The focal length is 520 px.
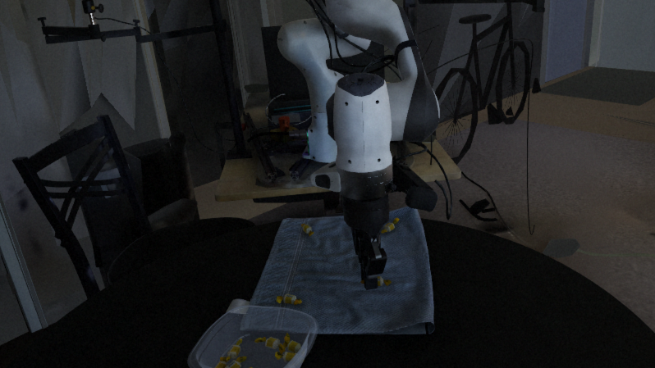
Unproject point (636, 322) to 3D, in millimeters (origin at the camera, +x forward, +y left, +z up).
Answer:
(839, -504, -226)

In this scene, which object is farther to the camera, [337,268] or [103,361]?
[337,268]

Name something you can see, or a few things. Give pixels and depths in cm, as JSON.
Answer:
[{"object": "chair", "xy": [160, 241], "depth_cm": 183.8}]

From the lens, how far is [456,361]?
798 mm

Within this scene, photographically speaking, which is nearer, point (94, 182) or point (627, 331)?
point (627, 331)

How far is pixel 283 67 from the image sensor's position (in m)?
1.75

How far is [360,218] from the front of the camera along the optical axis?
80.7cm

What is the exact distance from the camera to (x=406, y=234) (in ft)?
3.78

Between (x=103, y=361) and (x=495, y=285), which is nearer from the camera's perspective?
(x=103, y=361)

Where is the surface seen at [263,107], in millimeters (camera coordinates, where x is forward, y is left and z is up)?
(2242, 273, 329)

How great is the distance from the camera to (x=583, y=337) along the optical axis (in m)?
0.82

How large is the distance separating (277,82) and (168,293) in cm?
93.0

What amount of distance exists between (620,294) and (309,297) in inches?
64.78

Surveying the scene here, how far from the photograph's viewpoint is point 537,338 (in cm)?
82.8

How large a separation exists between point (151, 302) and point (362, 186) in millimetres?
511

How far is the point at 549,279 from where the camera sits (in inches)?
38.08

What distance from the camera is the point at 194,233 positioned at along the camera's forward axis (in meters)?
1.86

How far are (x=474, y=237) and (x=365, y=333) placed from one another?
1.276 feet
